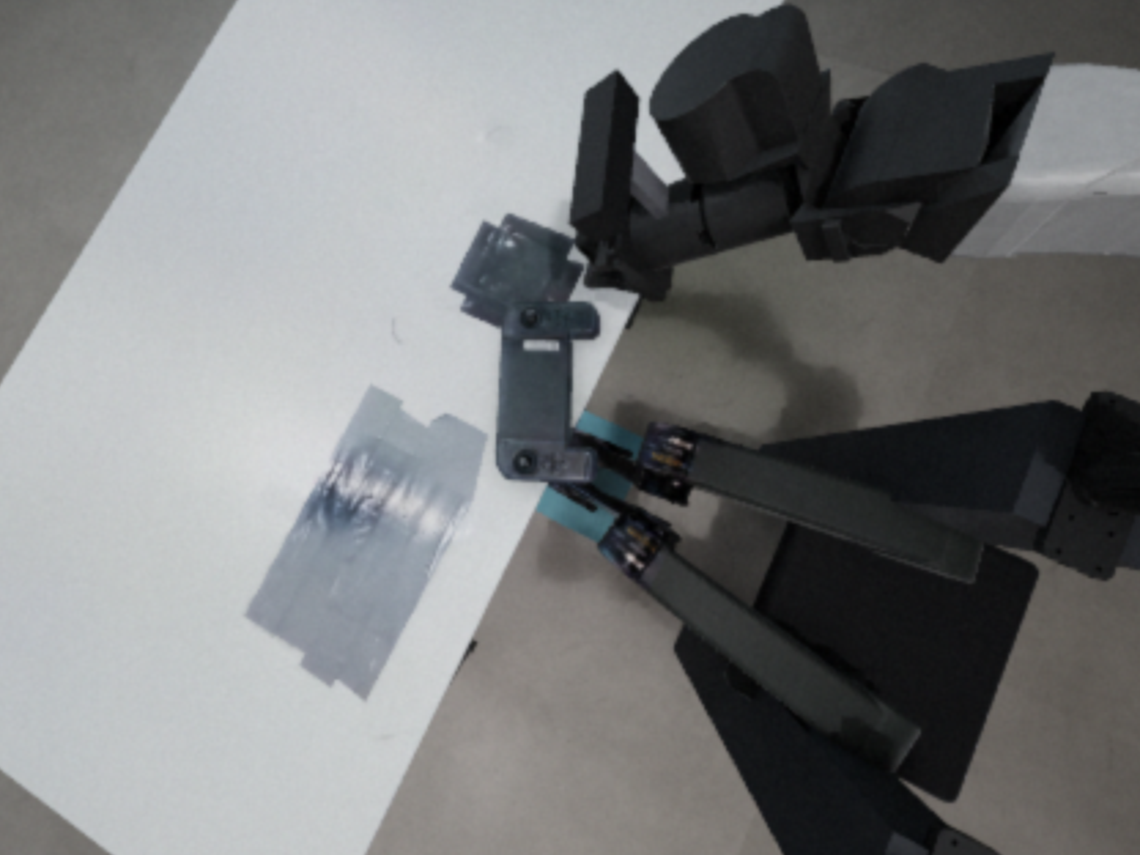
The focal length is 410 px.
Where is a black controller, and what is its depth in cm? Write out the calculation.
Position in the image: (535, 352)
Edges: (545, 482), (549, 302)
Size in pixels = √((549 − 545)² + (482 − 302)²) = 180 px
True size ≈ 21.7 cm
Distance = focal length × true size ÷ size in pixels = 410 × 21.7 ÷ 180 = 49.4 cm
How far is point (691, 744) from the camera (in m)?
1.12
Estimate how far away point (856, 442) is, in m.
0.78
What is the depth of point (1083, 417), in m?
0.46
